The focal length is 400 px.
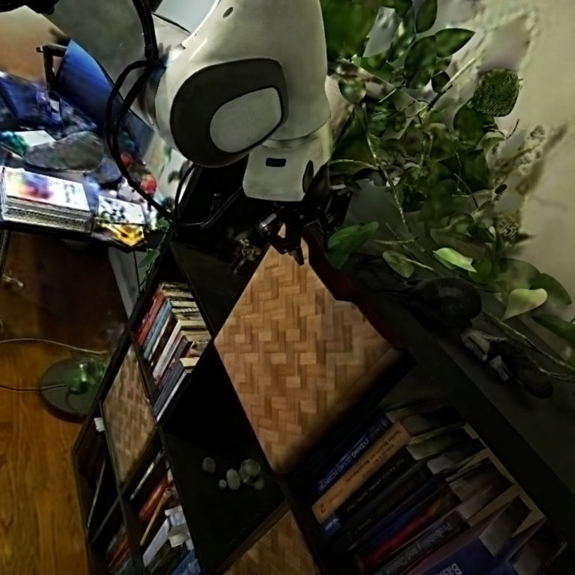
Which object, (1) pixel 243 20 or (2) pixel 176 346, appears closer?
(1) pixel 243 20

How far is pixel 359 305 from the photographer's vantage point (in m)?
0.99

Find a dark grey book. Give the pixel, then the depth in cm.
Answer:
(449,524), 50.0 cm

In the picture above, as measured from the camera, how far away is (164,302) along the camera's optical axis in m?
1.13

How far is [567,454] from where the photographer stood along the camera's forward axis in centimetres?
44.2

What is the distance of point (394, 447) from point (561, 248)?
1.668 ft

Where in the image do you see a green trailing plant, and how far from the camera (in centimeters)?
[371,138], 73.3 centimeters

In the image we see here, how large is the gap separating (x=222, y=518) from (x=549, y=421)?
0.76 meters

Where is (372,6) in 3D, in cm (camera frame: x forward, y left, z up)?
(77.9, -16.4, 54.3)

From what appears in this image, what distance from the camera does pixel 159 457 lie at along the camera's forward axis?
1.09m

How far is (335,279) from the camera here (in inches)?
36.15

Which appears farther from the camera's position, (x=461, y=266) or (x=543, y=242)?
(x=543, y=242)

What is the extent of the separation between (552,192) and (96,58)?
0.80 meters

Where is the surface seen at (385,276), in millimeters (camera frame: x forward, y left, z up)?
(563, -137, 15)

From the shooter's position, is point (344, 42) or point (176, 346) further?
point (176, 346)

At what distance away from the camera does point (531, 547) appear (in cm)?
47.6

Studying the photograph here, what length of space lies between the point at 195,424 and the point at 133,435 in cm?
21.7

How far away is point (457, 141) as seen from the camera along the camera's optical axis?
805 mm

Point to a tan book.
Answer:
(324,507)

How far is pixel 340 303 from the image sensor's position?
59.9 centimetres
